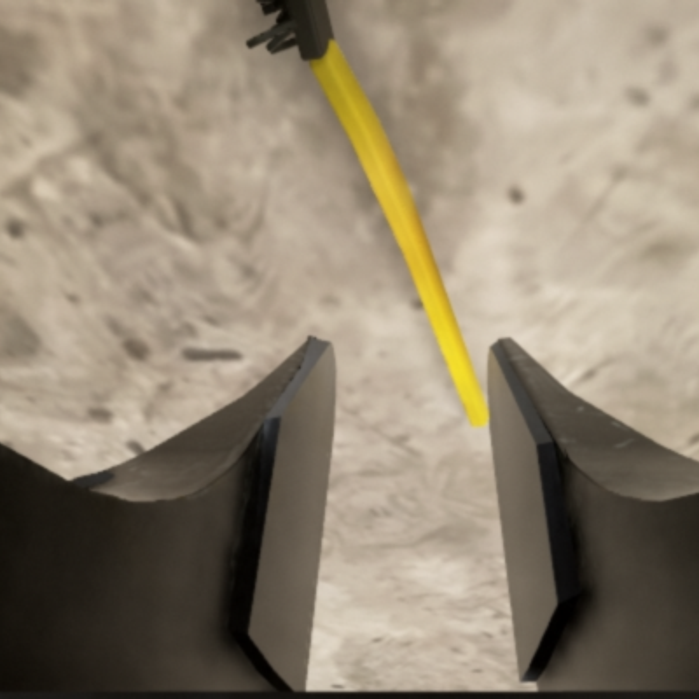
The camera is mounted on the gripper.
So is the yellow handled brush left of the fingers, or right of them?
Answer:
left
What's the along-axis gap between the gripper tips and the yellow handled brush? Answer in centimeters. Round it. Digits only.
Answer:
5
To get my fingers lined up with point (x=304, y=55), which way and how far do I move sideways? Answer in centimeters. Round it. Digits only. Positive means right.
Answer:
-2
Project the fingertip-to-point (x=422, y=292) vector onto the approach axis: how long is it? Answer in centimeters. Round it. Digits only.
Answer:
4
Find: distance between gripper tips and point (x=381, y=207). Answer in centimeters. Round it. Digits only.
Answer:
5
